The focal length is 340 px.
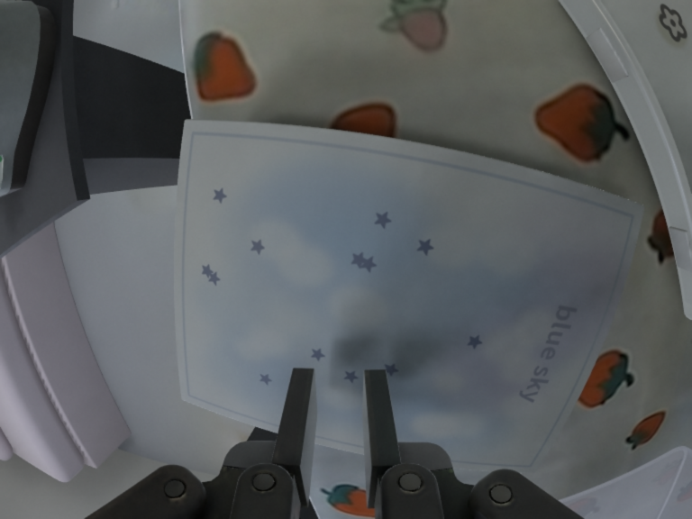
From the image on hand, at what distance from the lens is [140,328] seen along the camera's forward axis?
108.7 centimetres

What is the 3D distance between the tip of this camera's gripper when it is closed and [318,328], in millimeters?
23

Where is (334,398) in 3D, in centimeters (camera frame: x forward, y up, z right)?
(12.1, -5.2, -0.4)

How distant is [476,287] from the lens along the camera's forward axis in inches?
4.03

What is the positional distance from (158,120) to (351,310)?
0.351 metres

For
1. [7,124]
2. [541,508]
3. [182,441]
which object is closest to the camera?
[541,508]

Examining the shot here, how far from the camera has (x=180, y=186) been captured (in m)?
0.111

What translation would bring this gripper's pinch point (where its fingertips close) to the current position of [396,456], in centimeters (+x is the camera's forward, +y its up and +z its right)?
(-3.6, -0.2, 1.3)

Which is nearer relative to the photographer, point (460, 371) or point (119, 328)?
point (460, 371)

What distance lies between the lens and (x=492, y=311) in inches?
4.06

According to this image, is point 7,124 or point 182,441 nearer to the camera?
point 7,124

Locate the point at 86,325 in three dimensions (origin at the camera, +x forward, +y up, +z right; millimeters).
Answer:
(1155, -285, -1117)

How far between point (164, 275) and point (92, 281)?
16.42 inches

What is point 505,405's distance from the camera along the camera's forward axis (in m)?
0.110

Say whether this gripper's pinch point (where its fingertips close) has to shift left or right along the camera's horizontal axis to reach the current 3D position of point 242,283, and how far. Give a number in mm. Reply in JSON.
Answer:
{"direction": "left", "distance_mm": 34}

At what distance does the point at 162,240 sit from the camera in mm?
980

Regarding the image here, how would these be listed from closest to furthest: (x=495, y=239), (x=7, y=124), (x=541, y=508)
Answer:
(x=541, y=508) → (x=495, y=239) → (x=7, y=124)

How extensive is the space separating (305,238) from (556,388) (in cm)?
10.8

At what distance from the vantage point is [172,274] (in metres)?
1.002

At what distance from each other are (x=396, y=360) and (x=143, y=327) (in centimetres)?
124.9

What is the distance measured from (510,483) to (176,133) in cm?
43.4

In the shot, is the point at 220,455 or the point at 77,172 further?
the point at 220,455

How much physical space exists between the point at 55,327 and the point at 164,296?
58.7cm

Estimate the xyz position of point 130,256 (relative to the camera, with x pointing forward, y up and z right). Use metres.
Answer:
(1.021, 0.011, -0.749)

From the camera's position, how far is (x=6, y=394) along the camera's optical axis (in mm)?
743

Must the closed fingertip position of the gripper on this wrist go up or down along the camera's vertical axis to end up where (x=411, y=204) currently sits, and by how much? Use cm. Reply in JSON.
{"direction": "up", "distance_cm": 5.9}

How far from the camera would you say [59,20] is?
0.141m
